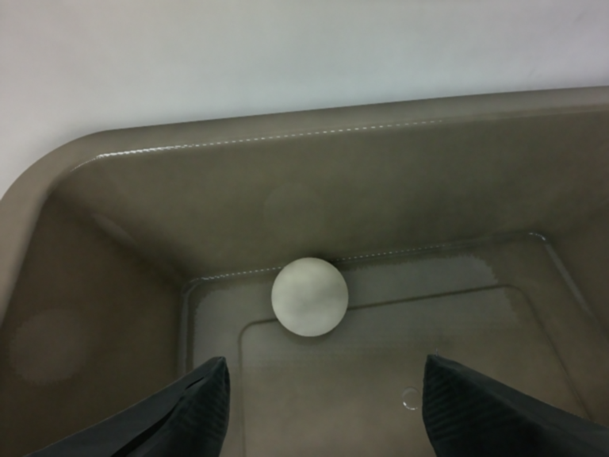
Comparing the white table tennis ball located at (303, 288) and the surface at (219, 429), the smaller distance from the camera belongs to the surface at (219, 429).
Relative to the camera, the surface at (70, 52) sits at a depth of 9.2 centimetres.
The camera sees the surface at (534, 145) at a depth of 14.2 centimetres.
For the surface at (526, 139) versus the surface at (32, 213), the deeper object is the surface at (526, 139).
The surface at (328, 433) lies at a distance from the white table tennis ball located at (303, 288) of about 7.3 centimetres.
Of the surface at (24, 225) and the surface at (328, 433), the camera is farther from the surface at (328, 433).
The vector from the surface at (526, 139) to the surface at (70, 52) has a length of 18.4 centimetres.
